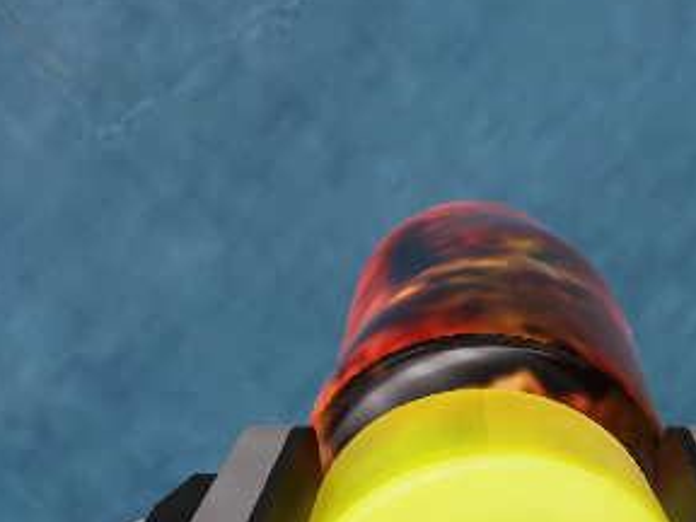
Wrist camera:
Depth reading at point (428,515)? Measure in millimetres. Number only.
60
What's the distance to point (80,477) from the camera position? Measure in millimetres. Number only.
328
Say the depth of point (392,105). Measure in millimetres. Number only.
275
Taking depth into account, what's the distance between point (392,105) and point (80,477)? Measure in millimetres. Number only.
211
distance camera point (465,138)
Measure in millimetres. Number only.
271
